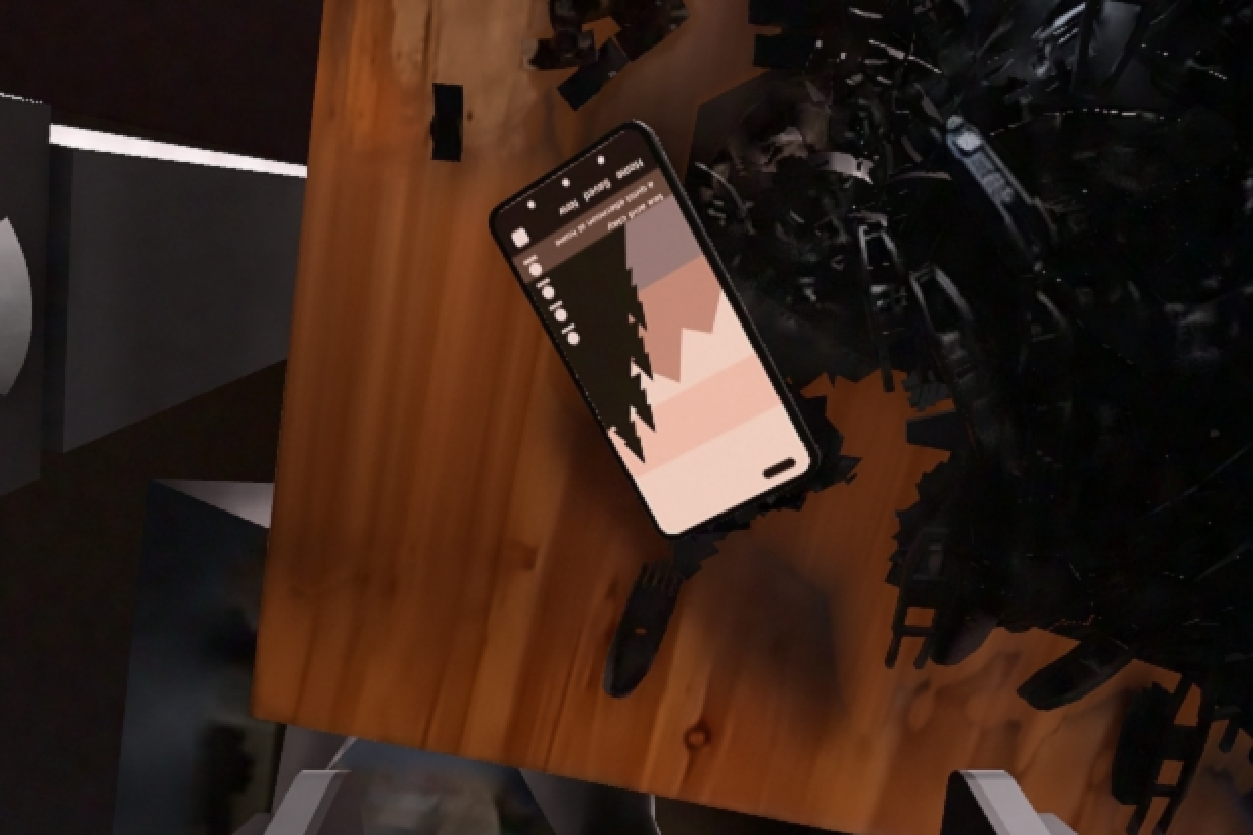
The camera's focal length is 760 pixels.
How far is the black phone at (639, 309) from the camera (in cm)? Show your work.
Actual size: about 16.5 cm
Edge pixels: (561, 162), (745, 509)
Apparent size = sqrt((745 - 561)^2 + (509 - 162)^2) = 393 px
Distance = focal length * actual size / apparent size = 760 * 16.5 / 393 = 31.9 cm
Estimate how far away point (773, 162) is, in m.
0.321
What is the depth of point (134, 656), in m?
0.650
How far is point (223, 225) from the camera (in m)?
0.461
